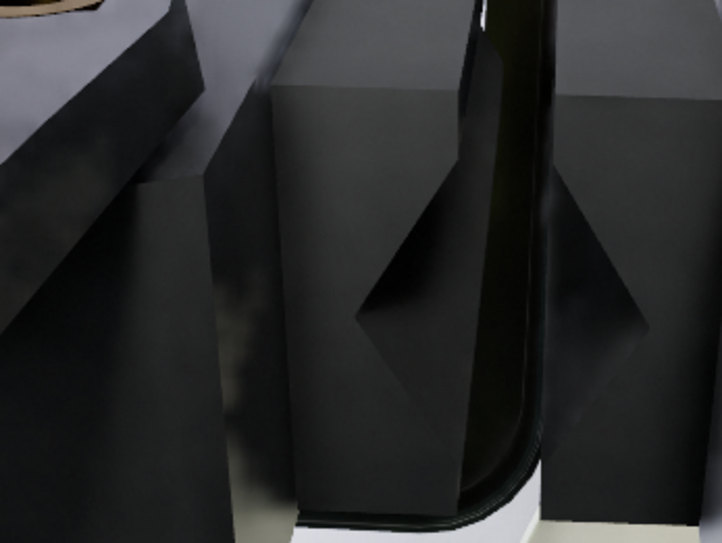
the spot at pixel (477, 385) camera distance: 0.12 m
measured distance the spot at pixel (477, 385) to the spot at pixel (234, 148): 0.07 m
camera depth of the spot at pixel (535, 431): 0.11 m
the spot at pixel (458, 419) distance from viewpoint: 0.07 m
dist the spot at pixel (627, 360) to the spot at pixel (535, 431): 0.05 m
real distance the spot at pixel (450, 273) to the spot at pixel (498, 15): 0.04 m
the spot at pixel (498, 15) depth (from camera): 0.12 m
